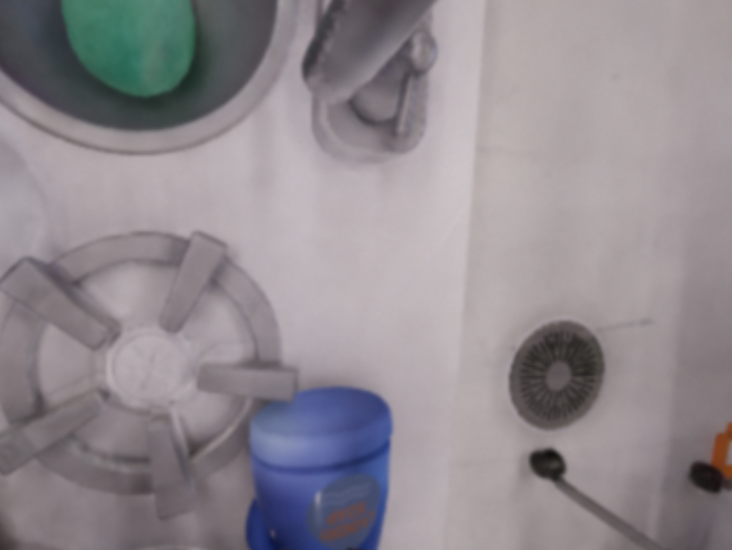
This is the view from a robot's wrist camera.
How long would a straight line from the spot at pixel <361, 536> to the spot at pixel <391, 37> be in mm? 206 millimetres
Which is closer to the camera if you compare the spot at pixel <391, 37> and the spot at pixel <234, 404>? The spot at pixel <391, 37>
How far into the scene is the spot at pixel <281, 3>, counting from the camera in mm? 192 millimetres
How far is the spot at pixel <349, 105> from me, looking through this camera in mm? 192 millimetres
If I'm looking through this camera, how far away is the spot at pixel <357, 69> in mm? 95 millimetres
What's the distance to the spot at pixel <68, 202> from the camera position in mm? 167 millimetres
